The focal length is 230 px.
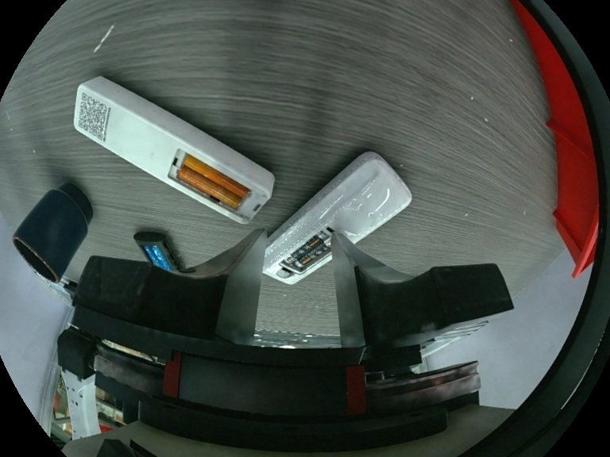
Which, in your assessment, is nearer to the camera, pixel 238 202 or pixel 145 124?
pixel 145 124

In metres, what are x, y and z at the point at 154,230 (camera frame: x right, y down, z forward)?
(-0.141, 0.002, 0.181)

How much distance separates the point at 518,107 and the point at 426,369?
0.803m

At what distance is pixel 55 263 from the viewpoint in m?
0.103

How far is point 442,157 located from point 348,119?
74 millimetres

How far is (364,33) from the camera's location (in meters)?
0.084

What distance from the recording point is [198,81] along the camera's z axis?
9.9 cm

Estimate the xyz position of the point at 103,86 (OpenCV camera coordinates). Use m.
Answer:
(-0.121, -0.085, 0.078)

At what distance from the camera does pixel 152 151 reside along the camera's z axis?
10.6 cm

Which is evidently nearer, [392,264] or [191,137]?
[191,137]

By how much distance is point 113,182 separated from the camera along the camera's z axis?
14.1 cm

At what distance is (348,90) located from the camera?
10.8 cm

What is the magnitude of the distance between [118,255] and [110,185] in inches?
4.53

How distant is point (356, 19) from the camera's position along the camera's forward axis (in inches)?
3.08

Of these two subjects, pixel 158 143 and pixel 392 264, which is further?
pixel 392 264

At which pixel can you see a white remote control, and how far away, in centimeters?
[135,137], 9.8 centimeters

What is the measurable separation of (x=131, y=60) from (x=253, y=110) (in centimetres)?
8.9

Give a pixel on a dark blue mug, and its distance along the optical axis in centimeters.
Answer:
(55, 224), 10.6 centimeters

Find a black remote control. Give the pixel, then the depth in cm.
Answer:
(162,244), 17.8 cm

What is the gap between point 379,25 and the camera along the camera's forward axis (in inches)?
3.13
